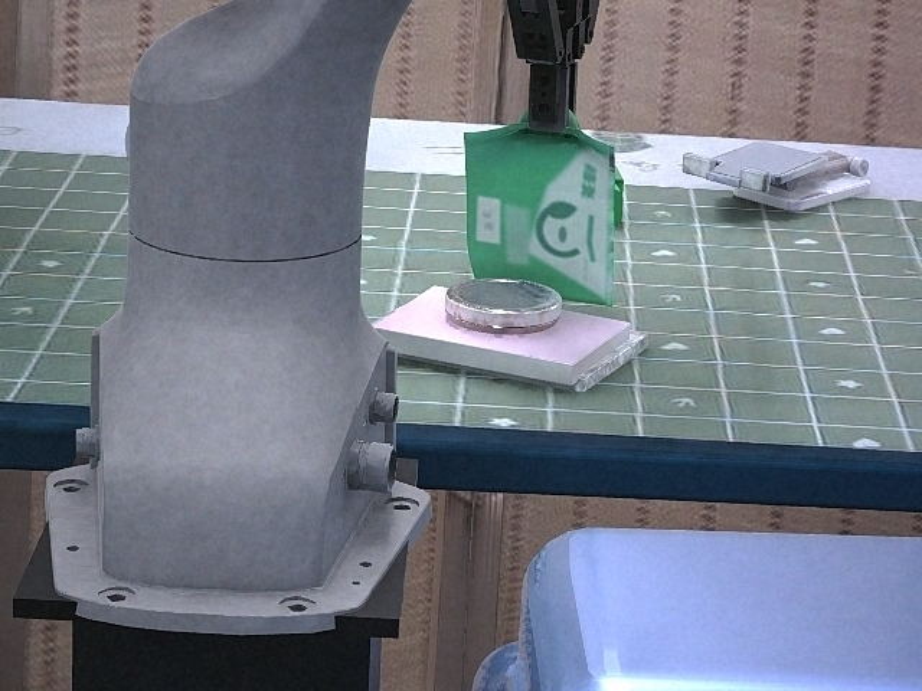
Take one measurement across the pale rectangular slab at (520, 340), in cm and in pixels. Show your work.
Actual span: about 14.1 cm
Edges: (383, 315), (626, 361)
Span in pixels = sqrt((626 - 383)^2 + (361 - 315)^2) = 247 px
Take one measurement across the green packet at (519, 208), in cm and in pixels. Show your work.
Actual span: about 9.0 cm
Edges: (466, 208), (615, 208)
Span in pixels = 615 - 466 = 149 px
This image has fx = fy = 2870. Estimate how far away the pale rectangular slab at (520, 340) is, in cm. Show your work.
Depth = focal length * actual span / span in pixels = 2870 * 14.1 / 247 = 163.8 cm
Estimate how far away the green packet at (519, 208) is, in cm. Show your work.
Depth = focal length * actual span / span in pixels = 2870 * 9.0 / 149 = 173.4 cm
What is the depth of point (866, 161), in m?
2.037
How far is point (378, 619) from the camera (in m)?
1.261
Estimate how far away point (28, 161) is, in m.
2.004
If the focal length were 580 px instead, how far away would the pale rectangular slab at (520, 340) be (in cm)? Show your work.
Depth = focal length * actual span / span in pixels = 580 * 14.1 / 247 = 33.1 cm
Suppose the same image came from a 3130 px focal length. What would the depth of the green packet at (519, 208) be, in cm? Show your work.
Depth = focal length * actual span / span in pixels = 3130 * 9.0 / 149 = 189.1 cm
